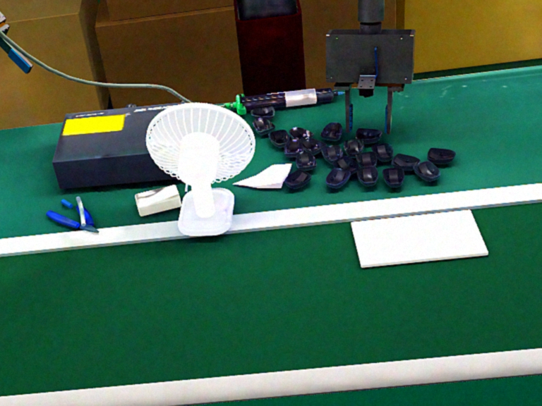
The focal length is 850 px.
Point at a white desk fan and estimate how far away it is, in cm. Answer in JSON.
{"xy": [208, 153], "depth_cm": 131.8}
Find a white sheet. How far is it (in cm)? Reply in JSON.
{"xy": [274, 173], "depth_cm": 144.8}
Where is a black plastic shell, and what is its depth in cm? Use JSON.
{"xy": [397, 161], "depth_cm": 143.8}
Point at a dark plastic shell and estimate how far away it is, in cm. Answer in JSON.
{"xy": [363, 134], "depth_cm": 151.8}
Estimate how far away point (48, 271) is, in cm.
136.8
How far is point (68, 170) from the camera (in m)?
1.497
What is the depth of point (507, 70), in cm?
163.1
